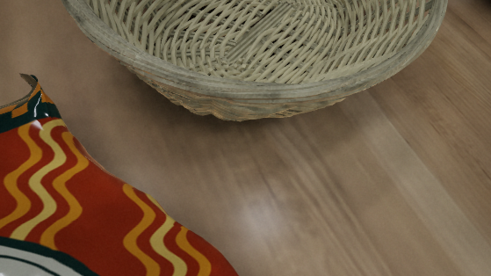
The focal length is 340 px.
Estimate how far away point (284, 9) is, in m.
0.23
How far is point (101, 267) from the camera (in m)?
0.08
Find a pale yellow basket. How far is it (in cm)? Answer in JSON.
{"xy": [176, 83], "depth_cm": 10.5}
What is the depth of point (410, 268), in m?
0.15
